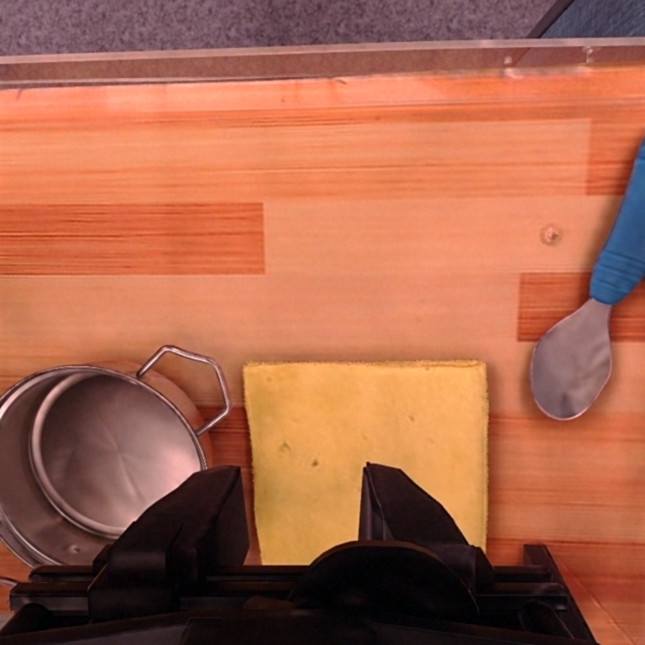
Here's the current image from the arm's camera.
Operator: Of the blue handled spoon seen at (x=579, y=345) and the spot at (x=193, y=605), which sits deeper in the scene?
[A] the blue handled spoon seen at (x=579, y=345)
[B] the spot at (x=193, y=605)
Robot: A
Operator: Report the depth value at the spot at (x=103, y=474).
[A] 4 inches
[B] 5 inches
[C] 10 inches
[D] 7 inches
Robot: C
Operator: how far between the blue handled spoon seen at (x=579, y=345) and the spot at (x=103, y=474)
[A] 17 inches
[B] 9 inches
[C] 31 inches
[D] 5 inches
Robot: B
Operator: How far is the spot at (x=537, y=286) from where the picture was taken?
[A] 9 inches
[B] 30 inches
[C] 54 inches
[D] 16 inches
Robot: A
Operator: Where along the depth axis is the spot at (x=322, y=119), counting from the camera?
[A] 5 inches
[B] 9 inches
Robot: B
Operator: What's the camera depth reading for the spot at (x=610, y=206)?
[A] 9 inches
[B] 16 inches
[C] 5 inches
Robot: A
